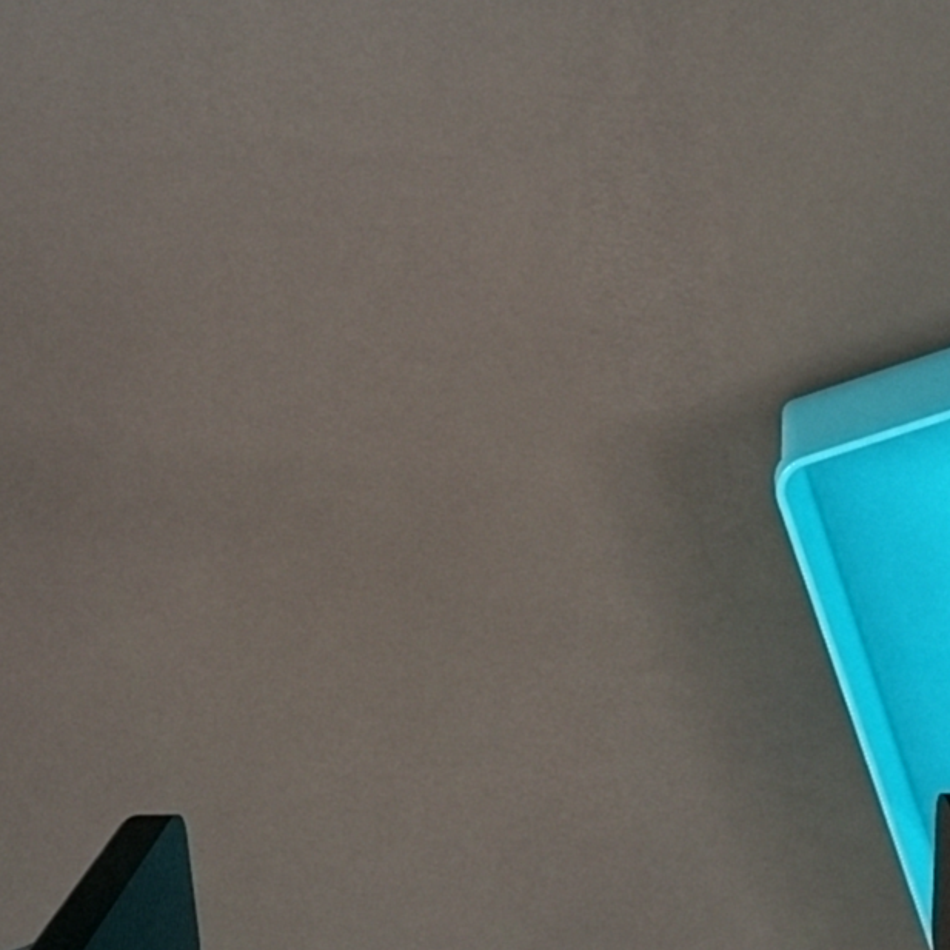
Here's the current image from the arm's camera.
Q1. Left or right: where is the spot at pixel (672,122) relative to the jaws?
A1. right

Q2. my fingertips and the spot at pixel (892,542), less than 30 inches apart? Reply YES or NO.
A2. YES

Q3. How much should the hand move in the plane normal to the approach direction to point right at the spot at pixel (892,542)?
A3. 5.0 inches to the right and 3.4 inches down

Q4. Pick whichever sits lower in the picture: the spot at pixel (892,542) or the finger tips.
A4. the finger tips

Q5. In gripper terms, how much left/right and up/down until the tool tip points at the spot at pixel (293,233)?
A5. 5.2 inches to the left and 1.8 inches up

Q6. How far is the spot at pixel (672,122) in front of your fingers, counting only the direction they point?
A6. 16.1 inches

